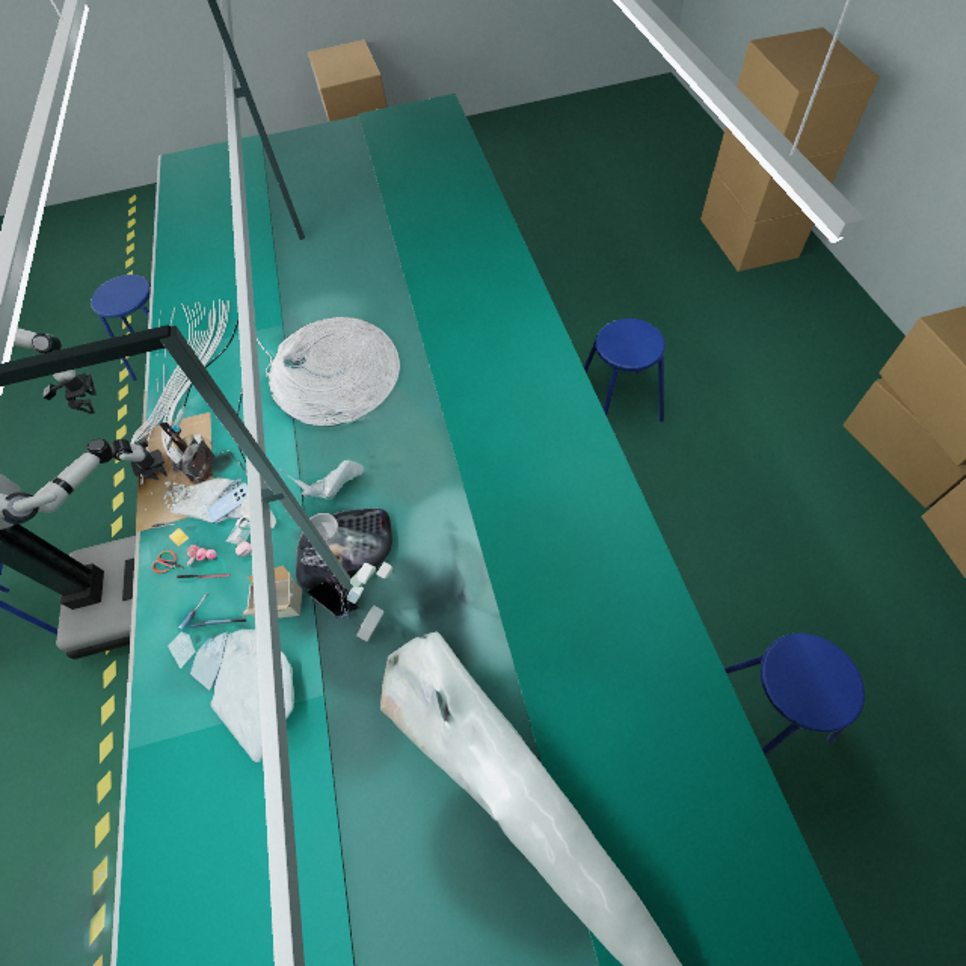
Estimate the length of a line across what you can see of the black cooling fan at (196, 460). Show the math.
Real span: about 13.3 cm
Edge pixels: (187, 476), (206, 444)
Span in the image = sqrt((206 - 187)^2 + (476 - 444)^2) = 37 px
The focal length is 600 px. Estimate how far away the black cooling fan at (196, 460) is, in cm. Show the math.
Distance = focal length * real span / span in the image = 600 * 13.3 / 37 = 215.7 cm
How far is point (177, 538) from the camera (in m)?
2.072
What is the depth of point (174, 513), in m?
2.125
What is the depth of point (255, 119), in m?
2.425
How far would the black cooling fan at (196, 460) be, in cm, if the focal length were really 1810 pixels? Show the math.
Distance = focal length * real span / span in the image = 1810 * 13.3 / 37 = 650.6 cm
